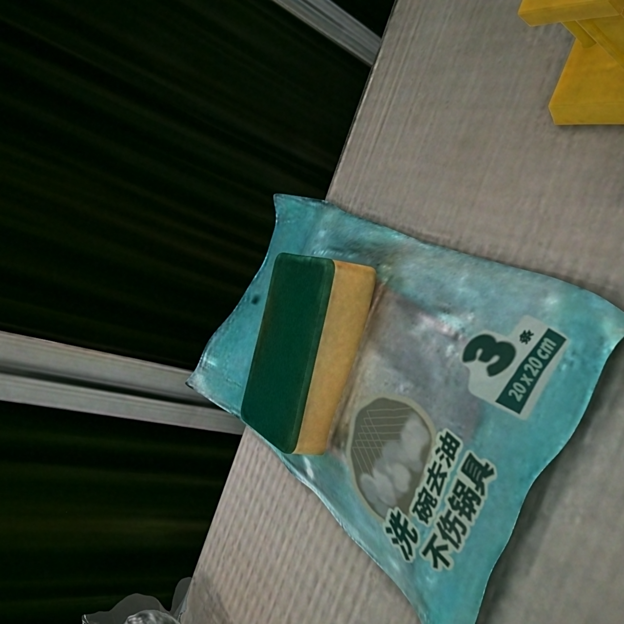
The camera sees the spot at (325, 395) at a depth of 31.7 centimetres.
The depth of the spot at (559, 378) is 23.7 centimetres.
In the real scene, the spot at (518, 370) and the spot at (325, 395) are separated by 10.7 centimetres, point to point.
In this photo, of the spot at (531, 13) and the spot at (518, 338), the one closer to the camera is the spot at (531, 13).
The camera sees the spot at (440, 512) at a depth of 25.7 centimetres.
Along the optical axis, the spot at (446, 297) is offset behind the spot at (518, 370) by 4.4 centimetres.
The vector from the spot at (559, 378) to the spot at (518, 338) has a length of 2.7 centimetres.
